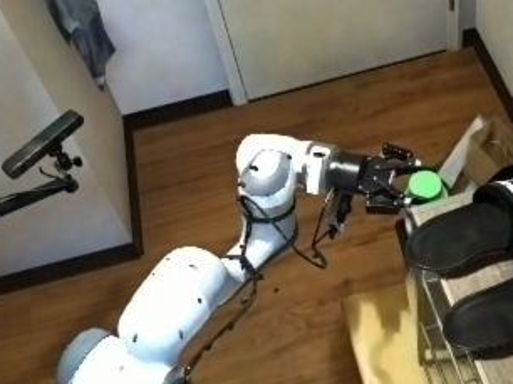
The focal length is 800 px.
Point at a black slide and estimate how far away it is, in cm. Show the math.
Location: (436, 245)
Opposite edges: (487, 184), (503, 252)
Size in pixels = √((503 - 487)² + (252 - 184)²) = 70 px
Physical size ≈ 10.6 cm
Depth = focal length × physical size / size in pixels = 800 × 10.6 / 70 = 121.1 cm
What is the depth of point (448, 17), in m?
3.25
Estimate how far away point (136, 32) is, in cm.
296.0
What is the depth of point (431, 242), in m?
1.25
